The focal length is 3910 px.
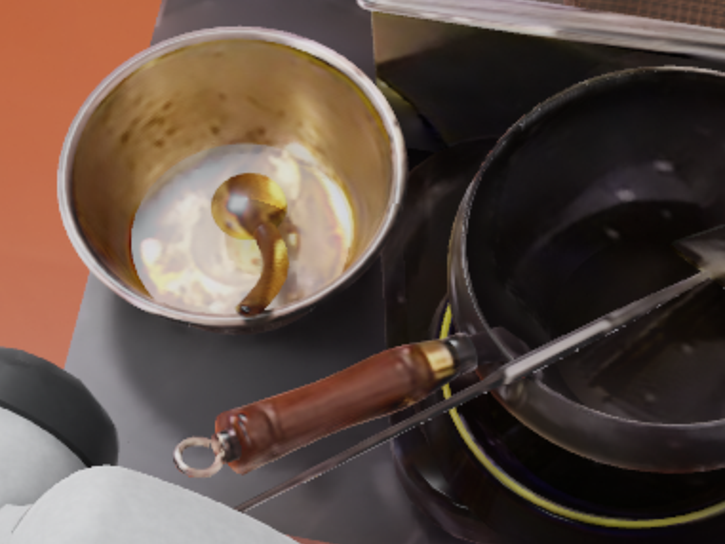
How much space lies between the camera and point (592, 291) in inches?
92.43

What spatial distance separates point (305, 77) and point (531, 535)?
0.349 metres

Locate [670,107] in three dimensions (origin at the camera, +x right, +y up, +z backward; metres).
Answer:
(0.184, 0.098, -2.338)

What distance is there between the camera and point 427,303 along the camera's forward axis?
7.823 ft

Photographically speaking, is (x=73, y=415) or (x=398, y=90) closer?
(x=73, y=415)

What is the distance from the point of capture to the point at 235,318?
2347 millimetres

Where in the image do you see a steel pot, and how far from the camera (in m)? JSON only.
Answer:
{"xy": [217, 136], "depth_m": 2.496}

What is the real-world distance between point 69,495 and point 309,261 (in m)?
0.790

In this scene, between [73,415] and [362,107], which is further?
[362,107]

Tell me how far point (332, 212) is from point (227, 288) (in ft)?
0.278

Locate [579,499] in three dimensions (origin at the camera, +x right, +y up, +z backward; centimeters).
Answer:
(12.8, -13.4, -230.6)

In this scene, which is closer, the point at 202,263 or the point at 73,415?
the point at 73,415

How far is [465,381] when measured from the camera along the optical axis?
2.331 metres

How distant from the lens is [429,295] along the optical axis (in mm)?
2387

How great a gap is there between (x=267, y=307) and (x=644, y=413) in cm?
27.0

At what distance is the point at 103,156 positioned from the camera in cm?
244.2

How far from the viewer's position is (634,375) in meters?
2.318

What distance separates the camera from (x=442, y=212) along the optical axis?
241.6 centimetres
